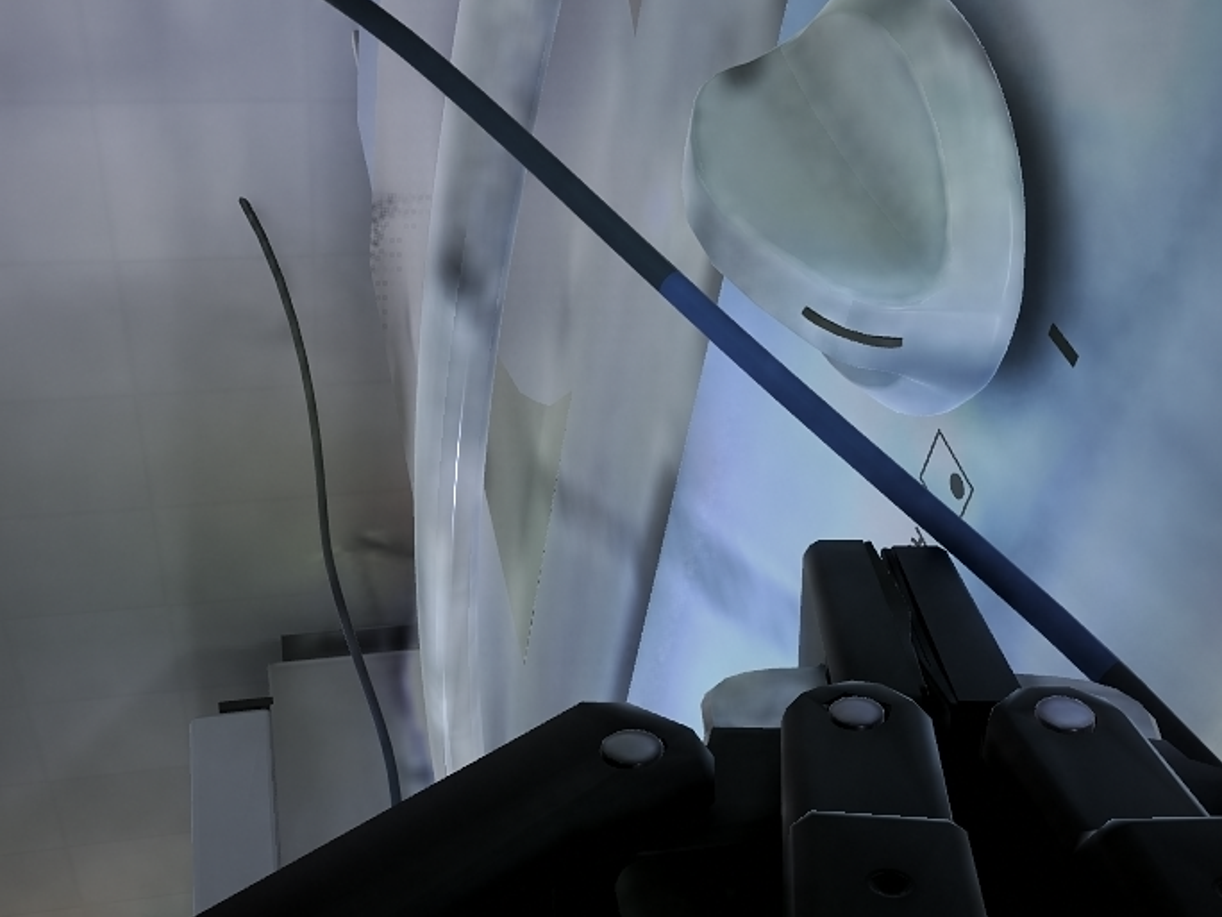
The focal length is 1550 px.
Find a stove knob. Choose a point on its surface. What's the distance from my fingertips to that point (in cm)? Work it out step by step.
Where the fingertips would meet: at (872, 626), depth ~ 17.0 cm
Stove knob: at (910, 159), depth ~ 18.0 cm
Forward = object depth - fingertip depth = 18.0 - 17.0 = 1.0 cm
Right of the fingertips ~ 0.6 cm
Down from the fingertips ~ -5.3 cm
Straight-line distance = sqrt(forward**2 + right**2 + down**2) = sqrt(1.0**2 + 0.6**2 + (-5.3)**2) = 5.4 cm
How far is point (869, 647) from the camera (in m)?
0.140
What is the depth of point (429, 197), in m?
0.665
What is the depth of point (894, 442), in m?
0.222
